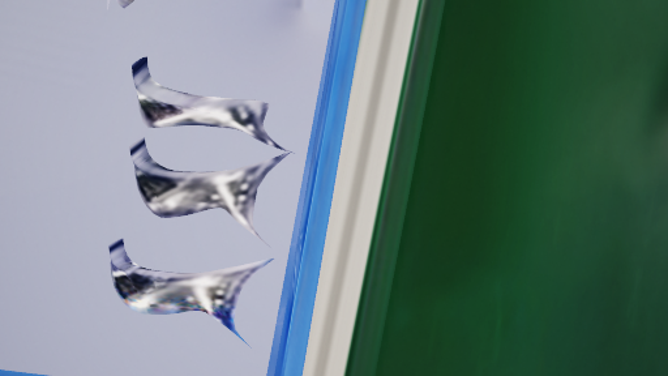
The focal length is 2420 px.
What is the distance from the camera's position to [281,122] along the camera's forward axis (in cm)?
170.2

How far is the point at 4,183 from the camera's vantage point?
168.2cm

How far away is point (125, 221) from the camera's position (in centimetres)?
168.0

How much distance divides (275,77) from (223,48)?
0.042 meters

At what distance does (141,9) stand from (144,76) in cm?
5.4

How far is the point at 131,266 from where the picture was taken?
5.424ft

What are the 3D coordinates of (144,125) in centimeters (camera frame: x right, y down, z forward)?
(-13.3, -4.3, 169.6)

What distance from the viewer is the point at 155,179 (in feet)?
5.460

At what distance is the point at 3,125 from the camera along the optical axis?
1.691m

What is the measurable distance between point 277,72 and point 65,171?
6.46 inches

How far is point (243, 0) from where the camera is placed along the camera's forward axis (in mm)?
1720

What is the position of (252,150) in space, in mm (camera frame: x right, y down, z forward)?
(-57, -26, 1696)

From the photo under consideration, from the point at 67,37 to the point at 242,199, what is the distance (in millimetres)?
172

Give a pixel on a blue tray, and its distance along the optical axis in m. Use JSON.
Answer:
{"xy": [299, 298], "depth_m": 1.617}

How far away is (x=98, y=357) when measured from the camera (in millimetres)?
1658
